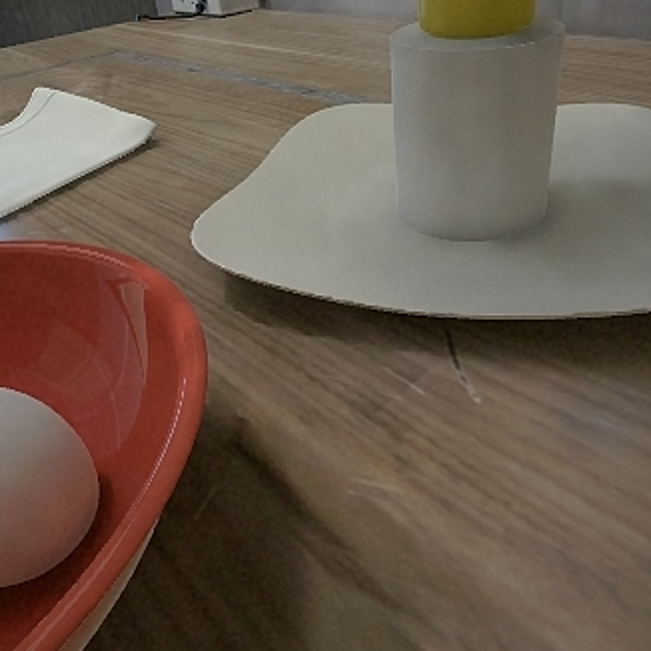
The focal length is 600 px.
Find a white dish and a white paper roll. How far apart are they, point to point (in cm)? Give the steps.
White dish: at (322, 204), depth ≈ 30.5 cm
White paper roll: at (498, 176), depth ≈ 24.5 cm
Gap in the image plane ≈ 7.2 cm
Depth gap = 30.5 − 24.5 = 6.0 cm
Straight-line distance = √(gap in the image plane² + depth gap²) = √(7.2² + 6.0²) = 9.4 cm
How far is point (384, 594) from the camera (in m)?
0.139
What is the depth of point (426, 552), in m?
0.147
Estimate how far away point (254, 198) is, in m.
0.297
